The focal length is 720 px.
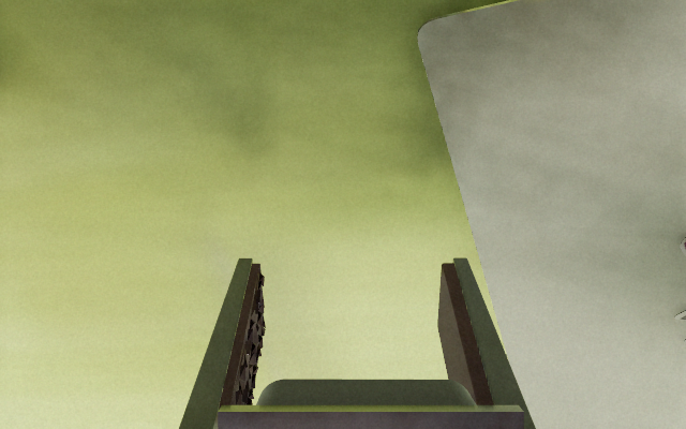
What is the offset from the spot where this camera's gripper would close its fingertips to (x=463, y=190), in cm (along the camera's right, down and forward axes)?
(3.4, -2.8, 3.4)

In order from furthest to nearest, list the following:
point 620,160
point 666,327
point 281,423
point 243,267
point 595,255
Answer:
point 666,327, point 595,255, point 620,160, point 243,267, point 281,423

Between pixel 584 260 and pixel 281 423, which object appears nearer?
pixel 281 423

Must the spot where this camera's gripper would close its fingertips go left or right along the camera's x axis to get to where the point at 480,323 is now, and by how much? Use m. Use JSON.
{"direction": "right", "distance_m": 0.027}

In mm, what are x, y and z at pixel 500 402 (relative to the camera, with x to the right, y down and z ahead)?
(29, 34, 131)

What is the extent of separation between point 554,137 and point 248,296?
0.317ft

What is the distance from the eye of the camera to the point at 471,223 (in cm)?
22.9

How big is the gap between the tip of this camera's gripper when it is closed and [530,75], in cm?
7.2

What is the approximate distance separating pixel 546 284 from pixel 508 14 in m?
0.111

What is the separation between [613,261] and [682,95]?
0.069 metres

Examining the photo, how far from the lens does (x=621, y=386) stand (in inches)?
11.86

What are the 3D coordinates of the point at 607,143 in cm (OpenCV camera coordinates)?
(7.4, -2.0, 20.1)

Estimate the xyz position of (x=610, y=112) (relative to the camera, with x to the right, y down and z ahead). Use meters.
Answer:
(0.071, -0.027, 0.193)

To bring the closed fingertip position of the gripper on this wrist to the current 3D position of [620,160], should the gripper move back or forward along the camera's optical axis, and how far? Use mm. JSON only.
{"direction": "forward", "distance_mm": 22}

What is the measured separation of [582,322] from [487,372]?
142mm

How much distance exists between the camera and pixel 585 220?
0.740ft

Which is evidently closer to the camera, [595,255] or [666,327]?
[595,255]

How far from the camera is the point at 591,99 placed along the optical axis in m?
0.190

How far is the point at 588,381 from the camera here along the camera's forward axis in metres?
0.299

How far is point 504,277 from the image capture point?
0.249 metres

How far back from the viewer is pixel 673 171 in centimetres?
20.8

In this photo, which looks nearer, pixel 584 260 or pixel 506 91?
pixel 506 91

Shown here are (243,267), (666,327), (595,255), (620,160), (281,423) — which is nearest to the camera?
(281,423)

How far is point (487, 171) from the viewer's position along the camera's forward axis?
211 millimetres

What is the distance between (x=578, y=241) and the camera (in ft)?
0.765

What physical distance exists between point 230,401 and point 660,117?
136mm
